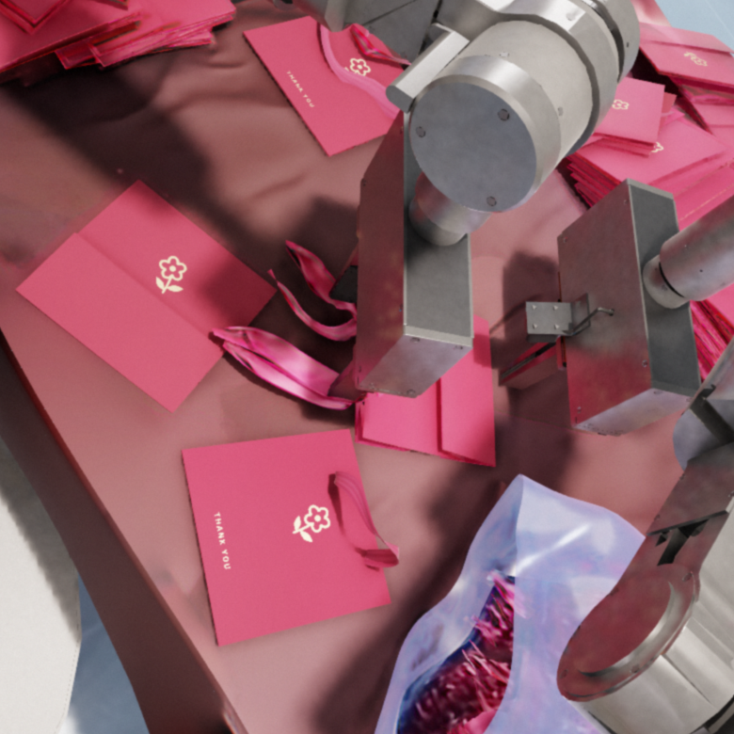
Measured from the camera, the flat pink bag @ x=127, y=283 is 58.7 centimeters away.
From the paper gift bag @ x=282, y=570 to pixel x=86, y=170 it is 33.7 centimeters.
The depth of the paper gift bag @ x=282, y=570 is 55.3 centimeters.
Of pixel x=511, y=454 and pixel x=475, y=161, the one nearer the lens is pixel x=475, y=161.
